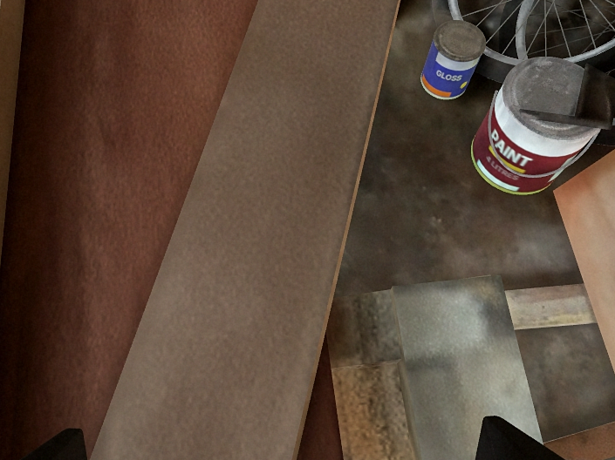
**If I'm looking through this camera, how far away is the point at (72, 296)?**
17.8cm

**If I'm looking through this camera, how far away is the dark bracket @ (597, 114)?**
91.6cm

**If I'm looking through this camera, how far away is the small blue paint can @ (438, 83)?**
110.7cm

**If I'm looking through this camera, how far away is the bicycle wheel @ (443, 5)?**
118.7cm

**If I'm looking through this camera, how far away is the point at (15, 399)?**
16.5cm

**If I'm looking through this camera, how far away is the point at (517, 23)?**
115.3cm

